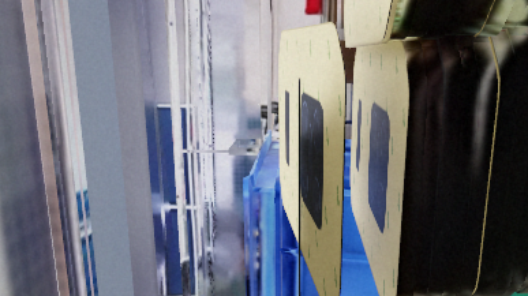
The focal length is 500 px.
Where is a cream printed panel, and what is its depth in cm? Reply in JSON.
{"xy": [326, 116], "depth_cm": 14.9}
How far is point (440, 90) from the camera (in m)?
0.137
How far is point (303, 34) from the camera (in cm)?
18.3
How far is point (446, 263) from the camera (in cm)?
14.9
